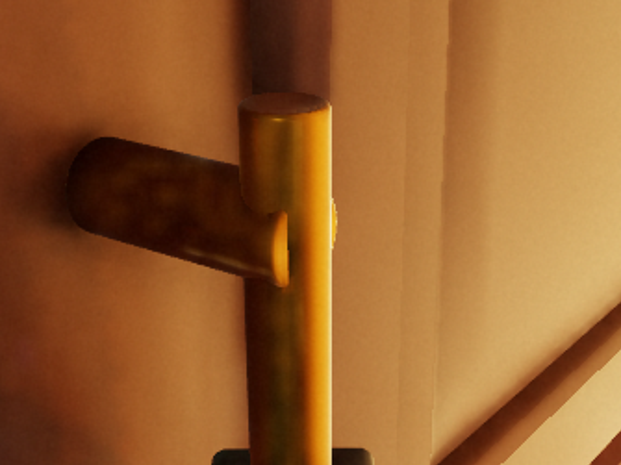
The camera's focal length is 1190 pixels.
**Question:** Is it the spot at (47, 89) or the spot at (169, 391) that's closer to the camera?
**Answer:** spot at (47, 89)

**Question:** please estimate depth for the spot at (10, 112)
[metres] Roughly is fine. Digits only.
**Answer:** 0.14

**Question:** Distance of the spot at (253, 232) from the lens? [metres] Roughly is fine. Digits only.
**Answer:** 0.13

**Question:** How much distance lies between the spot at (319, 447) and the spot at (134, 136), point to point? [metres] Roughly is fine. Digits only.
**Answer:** 0.05

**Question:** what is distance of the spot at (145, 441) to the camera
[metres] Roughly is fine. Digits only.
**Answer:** 0.17

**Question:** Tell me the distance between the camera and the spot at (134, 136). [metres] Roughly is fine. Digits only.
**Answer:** 0.15

